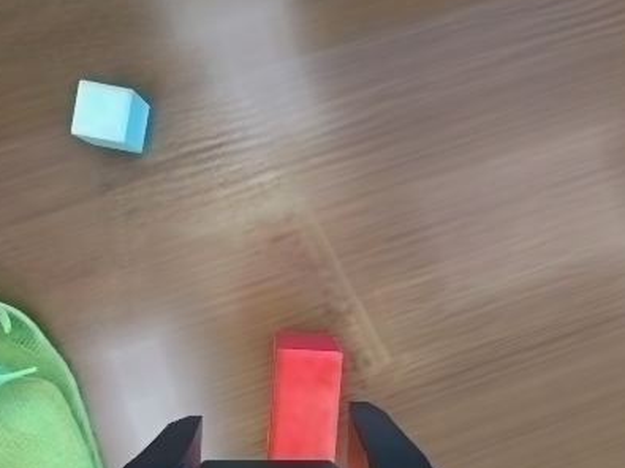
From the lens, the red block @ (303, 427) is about 171 millimetres away.
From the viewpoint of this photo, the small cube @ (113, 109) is 164 millimetres away.
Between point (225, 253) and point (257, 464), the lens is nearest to point (257, 464).
